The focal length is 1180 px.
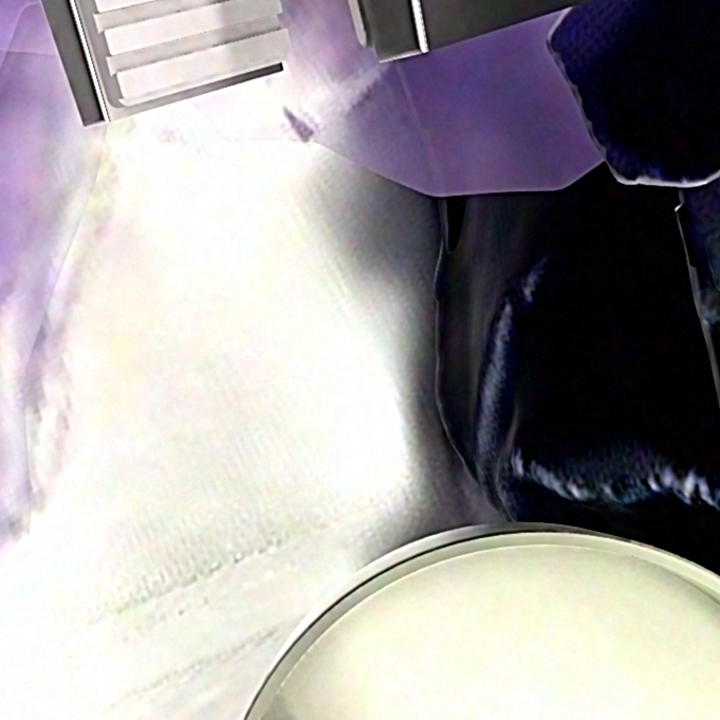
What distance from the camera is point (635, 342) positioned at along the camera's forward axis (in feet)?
0.96

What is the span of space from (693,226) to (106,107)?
0.538ft

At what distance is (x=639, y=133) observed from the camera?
0.24 metres

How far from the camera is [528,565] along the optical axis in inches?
7.56

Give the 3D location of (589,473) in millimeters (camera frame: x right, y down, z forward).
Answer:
(56, 27, 300)

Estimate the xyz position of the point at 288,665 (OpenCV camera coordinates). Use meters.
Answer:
(-0.010, 0.043, 0.170)

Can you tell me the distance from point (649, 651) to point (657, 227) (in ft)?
0.44

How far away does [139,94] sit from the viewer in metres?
0.11

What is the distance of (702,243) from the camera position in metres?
0.24

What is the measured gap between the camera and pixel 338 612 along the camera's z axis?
17.1 centimetres

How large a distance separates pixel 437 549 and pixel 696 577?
0.122 feet

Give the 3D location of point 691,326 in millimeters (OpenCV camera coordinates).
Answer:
(78, -8, 284)

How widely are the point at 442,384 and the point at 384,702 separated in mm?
209

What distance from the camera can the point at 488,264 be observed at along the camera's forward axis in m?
0.37

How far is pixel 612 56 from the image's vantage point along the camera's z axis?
24.1cm

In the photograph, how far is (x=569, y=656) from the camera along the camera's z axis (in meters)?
0.19
